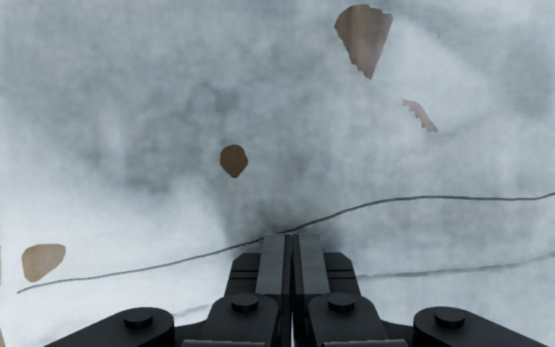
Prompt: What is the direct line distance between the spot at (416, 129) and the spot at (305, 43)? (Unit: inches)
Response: 1.4 in or so.

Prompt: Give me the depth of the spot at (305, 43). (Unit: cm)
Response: I'd say 15.3 cm.

